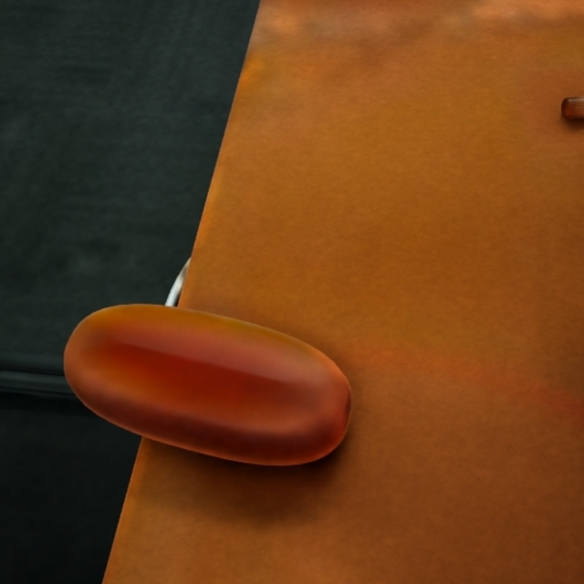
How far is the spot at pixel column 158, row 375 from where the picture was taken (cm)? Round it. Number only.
19
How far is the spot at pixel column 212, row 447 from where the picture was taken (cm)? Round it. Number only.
19
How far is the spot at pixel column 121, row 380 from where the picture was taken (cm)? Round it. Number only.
19
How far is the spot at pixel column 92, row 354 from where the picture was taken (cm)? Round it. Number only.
20
